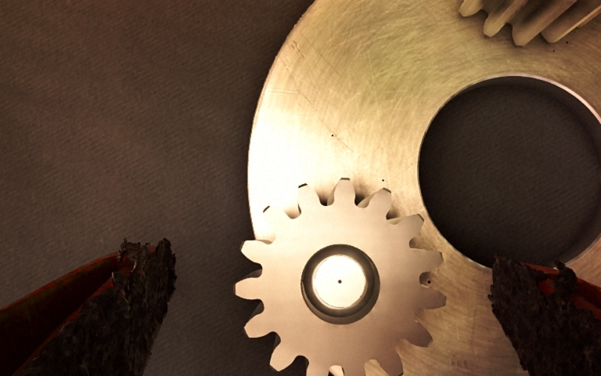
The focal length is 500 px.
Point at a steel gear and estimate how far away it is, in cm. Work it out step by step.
Pixel: (283, 287)
Edges: (340, 179), (340, 365)
Size in the image = 365 - 179 = 186 px
Actual size ≈ 3.6 cm
Depth = focal length × actual size / size in the image = 500 × 3.6 / 186 = 9.7 cm
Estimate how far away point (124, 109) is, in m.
0.14
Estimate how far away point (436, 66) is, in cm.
12.9
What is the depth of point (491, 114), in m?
0.14
